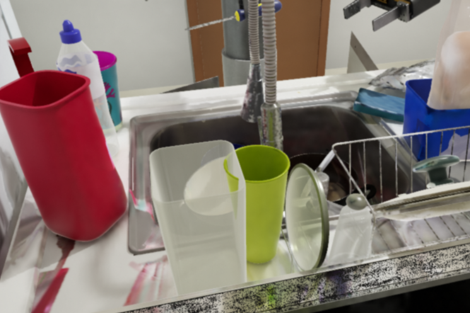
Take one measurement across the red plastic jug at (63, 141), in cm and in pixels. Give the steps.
True size ≈ 27.9 cm
Edges: (19, 37), (102, 234)
Size in the image = sqrt((102 - 19)^2 + (234 - 37)^2) = 214 px
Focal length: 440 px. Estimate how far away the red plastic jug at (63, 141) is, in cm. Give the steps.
Distance from the camera = focal length * true size / size in the image = 440 * 27.9 / 214 = 57.4 cm
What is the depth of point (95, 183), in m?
0.588
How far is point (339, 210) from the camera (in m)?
0.685
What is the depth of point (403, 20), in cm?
88.0
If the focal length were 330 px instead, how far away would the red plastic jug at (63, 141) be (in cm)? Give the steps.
Distance from the camera = focal length * true size / size in the image = 330 * 27.9 / 214 = 43.0 cm
